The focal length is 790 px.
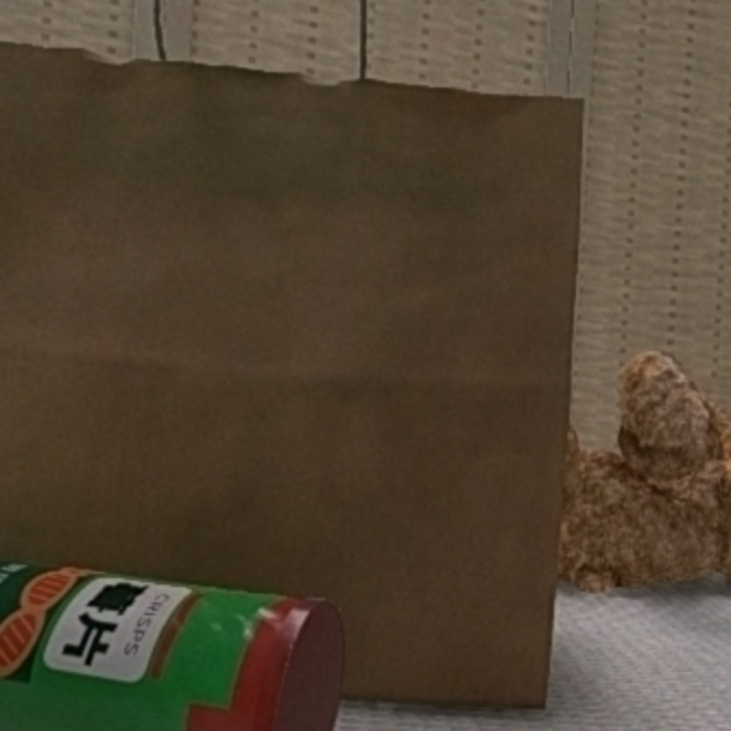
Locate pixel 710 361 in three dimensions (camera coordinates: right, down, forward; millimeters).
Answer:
(443, -4, 982)

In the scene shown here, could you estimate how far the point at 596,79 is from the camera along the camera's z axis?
0.975 metres

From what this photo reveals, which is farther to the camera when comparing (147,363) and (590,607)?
(590,607)

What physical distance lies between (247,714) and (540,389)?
0.199m

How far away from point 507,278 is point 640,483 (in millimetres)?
336

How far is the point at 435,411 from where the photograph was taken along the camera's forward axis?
1.184 feet

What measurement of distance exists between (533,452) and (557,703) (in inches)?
5.02

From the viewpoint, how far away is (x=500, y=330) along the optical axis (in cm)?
36.7

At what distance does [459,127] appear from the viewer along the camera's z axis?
0.374 m

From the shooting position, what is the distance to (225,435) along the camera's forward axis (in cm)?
35.9

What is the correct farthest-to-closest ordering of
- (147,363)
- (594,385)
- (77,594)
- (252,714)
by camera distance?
(594,385) > (147,363) > (77,594) > (252,714)

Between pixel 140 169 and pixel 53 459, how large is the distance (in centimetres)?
13.4

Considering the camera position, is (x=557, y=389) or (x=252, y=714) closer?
(x=252, y=714)

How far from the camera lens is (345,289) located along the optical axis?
36.6 centimetres

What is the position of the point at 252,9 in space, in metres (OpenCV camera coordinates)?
(-0.122, -0.387, 0.919)

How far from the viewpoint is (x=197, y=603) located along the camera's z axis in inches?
10.53

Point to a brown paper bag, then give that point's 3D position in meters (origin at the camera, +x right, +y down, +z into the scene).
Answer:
[385, 424], at (0.010, 0.028, 0.359)

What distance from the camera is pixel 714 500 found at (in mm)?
643
